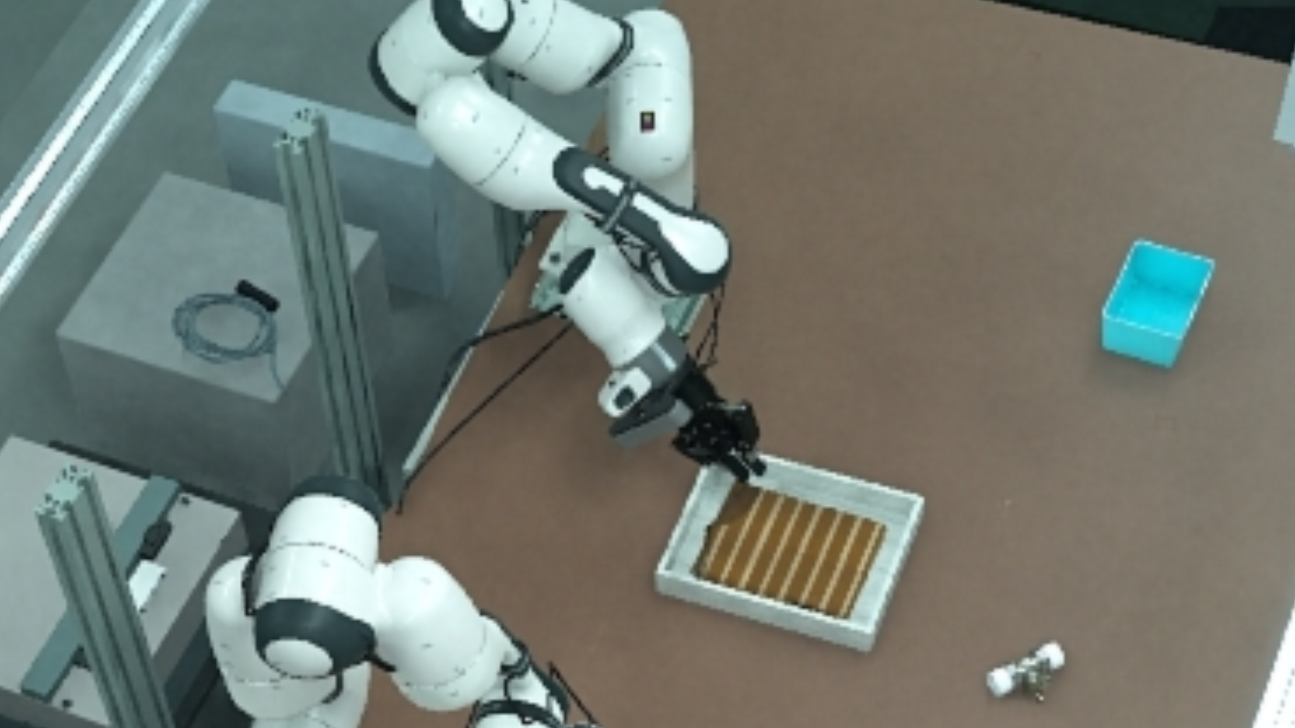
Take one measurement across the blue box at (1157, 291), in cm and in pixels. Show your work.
Actual span ~ 16.2 cm
Opposite edges: (1130, 356), (1175, 249)
Span in the image = sqrt((1175 - 1130)**2 + (356 - 249)**2) = 116 px
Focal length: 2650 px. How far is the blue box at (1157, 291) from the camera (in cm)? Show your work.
Distance = focal length * actual span / span in the image = 2650 * 16.2 / 116 = 370.1 cm
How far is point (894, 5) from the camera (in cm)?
398.3
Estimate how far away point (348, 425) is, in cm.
394.0
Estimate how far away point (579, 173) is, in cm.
320.8
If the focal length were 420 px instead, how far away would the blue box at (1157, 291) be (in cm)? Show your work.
Distance = focal length * actual span / span in the image = 420 * 16.2 / 116 = 58.7 cm
